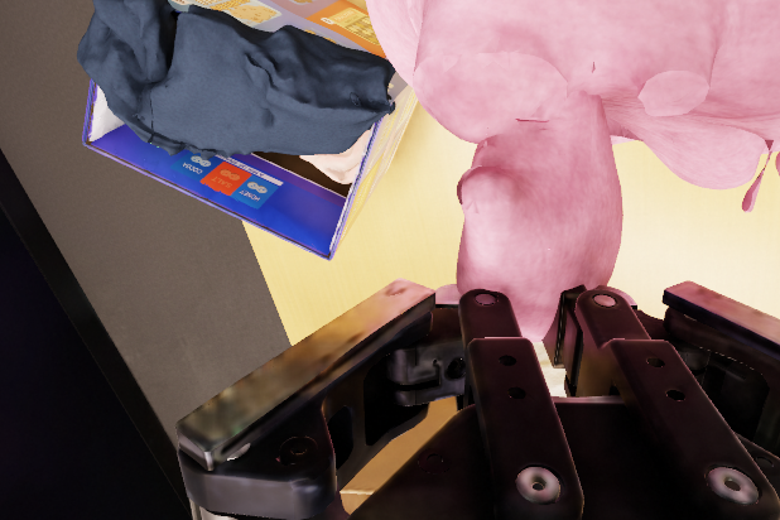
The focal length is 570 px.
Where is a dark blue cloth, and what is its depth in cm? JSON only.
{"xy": [198, 63], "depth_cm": 38.0}
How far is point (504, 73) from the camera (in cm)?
12.9
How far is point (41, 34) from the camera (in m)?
1.612
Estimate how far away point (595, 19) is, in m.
0.126
